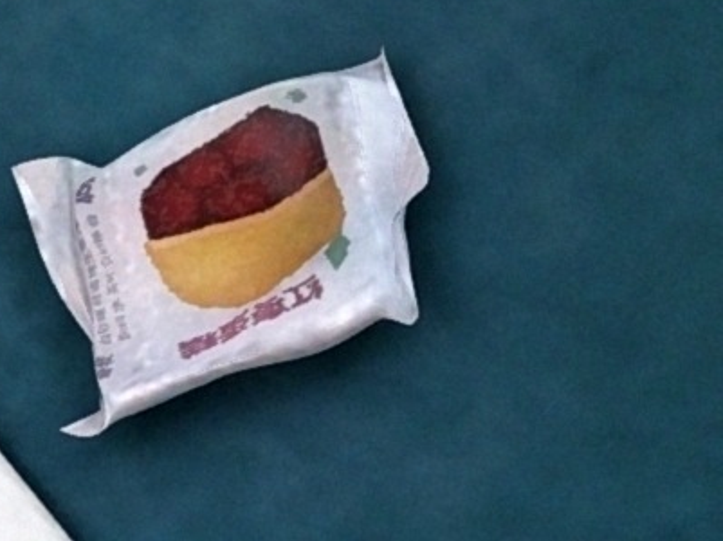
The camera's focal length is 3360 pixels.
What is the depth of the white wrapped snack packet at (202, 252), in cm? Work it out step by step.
Actual size ≈ 10.3 cm
Opposite edges: (63, 297), (427, 180)
Apparent size = √((427 − 63)² + (297 − 180)²) = 382 px
Distance from the camera = focal length × actual size ÷ apparent size = 3360 × 10.3 ÷ 382 = 90.6 cm
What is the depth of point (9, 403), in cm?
90.4
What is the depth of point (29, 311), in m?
0.916
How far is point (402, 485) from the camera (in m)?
0.849
